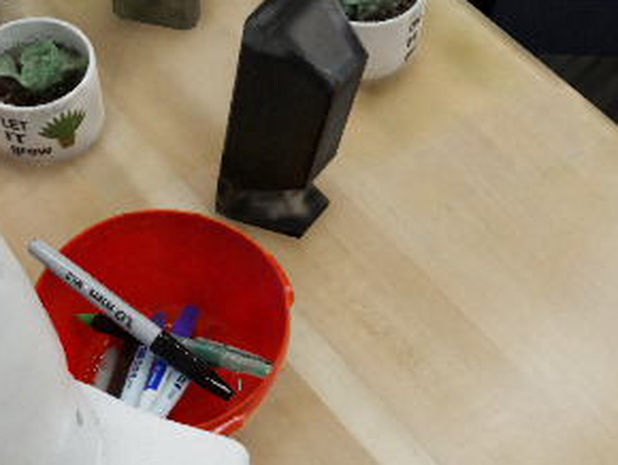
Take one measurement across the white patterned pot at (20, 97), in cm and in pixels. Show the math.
Physical size ~ 9.7 cm
Edges: (17, 19), (61, 161)
Apparent size = sqrt((61 - 17)**2 + (161 - 19)**2) = 149 px
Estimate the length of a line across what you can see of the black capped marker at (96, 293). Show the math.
Physical size ~ 8.4 cm
Edges: (30, 244), (155, 338)
Apparent size = sqrt((155 - 30)**2 + (338 - 244)**2) = 156 px
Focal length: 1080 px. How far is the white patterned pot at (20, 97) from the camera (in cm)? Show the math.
Depth = focal length * physical size / apparent size = 1080 * 9.7 / 149 = 70.3 cm
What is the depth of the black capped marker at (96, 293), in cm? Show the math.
Depth = focal length * physical size / apparent size = 1080 * 8.4 / 156 = 58.2 cm
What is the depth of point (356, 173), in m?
0.70
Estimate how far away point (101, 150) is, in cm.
72.1
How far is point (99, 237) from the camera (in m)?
0.60
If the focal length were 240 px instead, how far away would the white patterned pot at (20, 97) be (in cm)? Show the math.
Depth = focal length * physical size / apparent size = 240 * 9.7 / 149 = 15.6 cm
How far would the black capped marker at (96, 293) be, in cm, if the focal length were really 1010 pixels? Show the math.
Depth = focal length * physical size / apparent size = 1010 * 8.4 / 156 = 54.4 cm
